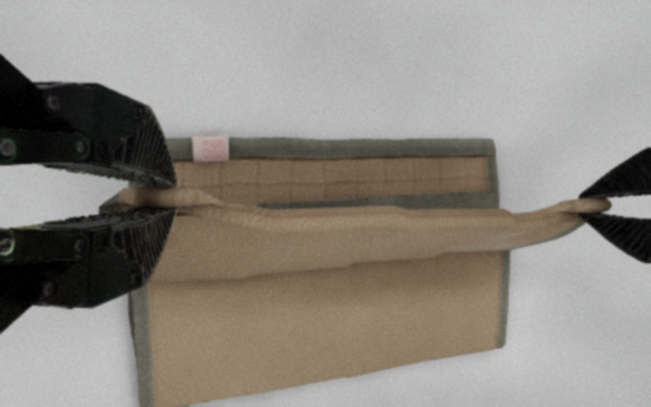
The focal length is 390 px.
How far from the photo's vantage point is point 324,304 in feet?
1.056

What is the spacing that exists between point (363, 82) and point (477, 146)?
12.9cm

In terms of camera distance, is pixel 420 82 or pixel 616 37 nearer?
pixel 420 82

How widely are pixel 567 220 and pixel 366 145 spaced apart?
0.164 metres

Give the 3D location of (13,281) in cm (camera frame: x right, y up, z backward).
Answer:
(-7.9, -2.0, -9.8)

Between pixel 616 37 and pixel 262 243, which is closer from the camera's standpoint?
pixel 262 243

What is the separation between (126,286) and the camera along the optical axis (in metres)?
0.140

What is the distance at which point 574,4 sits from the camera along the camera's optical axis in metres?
0.405

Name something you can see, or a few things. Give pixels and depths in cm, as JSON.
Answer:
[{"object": "brown fabric", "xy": [333, 299], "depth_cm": 32.4}]

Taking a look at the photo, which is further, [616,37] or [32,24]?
[616,37]

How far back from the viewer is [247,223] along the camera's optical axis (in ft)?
0.692

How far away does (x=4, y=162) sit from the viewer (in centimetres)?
8.8

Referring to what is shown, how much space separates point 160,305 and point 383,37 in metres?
0.286

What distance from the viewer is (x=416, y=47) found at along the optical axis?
353 millimetres

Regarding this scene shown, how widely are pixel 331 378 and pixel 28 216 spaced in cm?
26.3

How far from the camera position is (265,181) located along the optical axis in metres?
0.317

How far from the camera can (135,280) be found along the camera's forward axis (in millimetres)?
144

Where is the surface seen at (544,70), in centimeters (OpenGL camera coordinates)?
(22.5, 13.6, -39.8)
